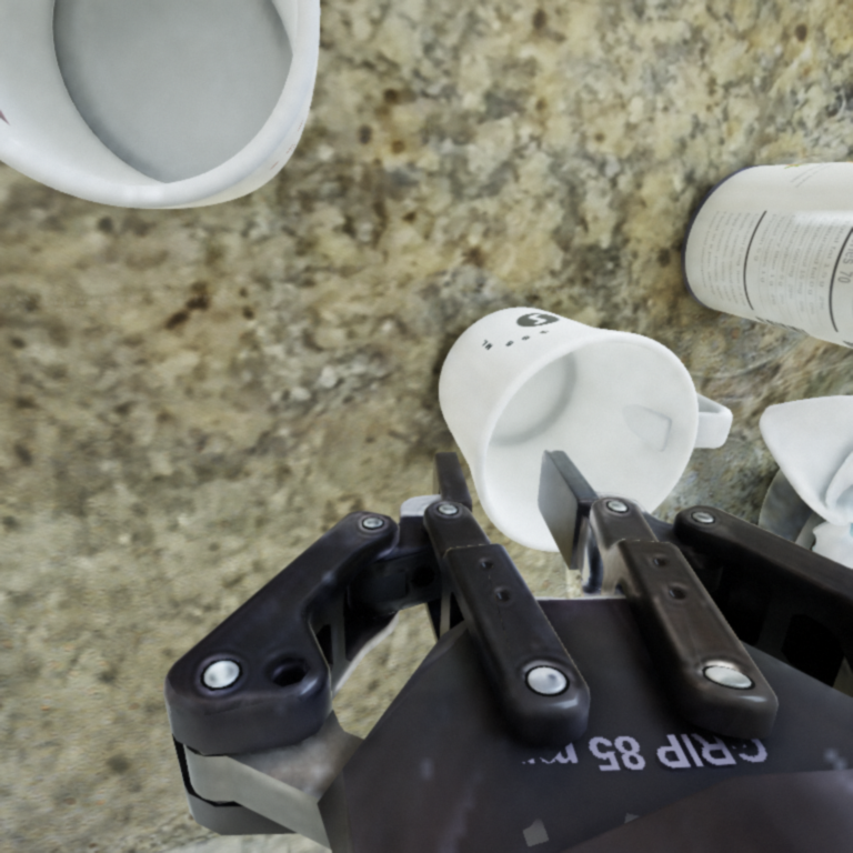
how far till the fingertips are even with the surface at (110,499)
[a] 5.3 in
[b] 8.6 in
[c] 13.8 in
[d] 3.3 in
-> d
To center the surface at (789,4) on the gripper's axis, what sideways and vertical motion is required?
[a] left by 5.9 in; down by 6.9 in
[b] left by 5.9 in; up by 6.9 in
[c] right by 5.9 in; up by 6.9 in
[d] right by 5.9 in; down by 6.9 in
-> c
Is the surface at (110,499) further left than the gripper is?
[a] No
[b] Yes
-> b
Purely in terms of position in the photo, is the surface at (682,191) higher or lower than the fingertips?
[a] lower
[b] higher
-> b
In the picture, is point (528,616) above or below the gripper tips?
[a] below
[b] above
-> a
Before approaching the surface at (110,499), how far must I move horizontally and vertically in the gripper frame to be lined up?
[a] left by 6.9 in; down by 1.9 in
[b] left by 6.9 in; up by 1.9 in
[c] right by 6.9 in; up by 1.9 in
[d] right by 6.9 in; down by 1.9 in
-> a
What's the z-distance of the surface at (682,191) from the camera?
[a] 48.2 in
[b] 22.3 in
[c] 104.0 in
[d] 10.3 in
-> d
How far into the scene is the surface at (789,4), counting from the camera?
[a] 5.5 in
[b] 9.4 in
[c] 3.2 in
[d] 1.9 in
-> b
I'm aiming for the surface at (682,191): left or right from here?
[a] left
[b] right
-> b
